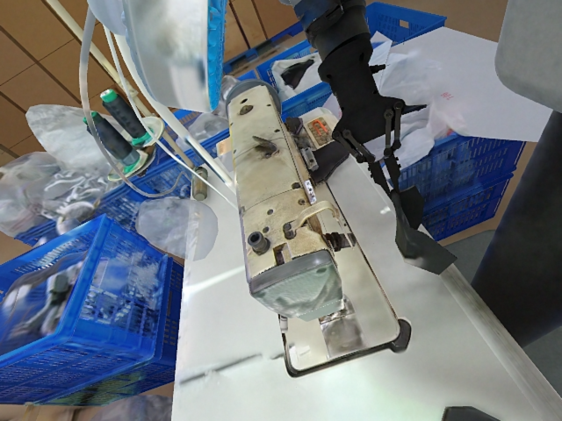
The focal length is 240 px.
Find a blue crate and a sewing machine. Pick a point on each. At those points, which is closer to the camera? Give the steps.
Blue crate: at (432, 201), depth ≈ 91.3 cm
Sewing machine: at (278, 198), depth ≈ 27.5 cm
Comparison: 27.5 < 91.3
Closer to the camera: sewing machine
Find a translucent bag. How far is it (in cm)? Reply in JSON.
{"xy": [166, 221], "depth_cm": 54.5}
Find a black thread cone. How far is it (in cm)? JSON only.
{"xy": [111, 103], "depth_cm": 51.1}
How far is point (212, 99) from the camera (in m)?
0.218
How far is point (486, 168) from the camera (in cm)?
86.0
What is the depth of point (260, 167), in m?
0.323
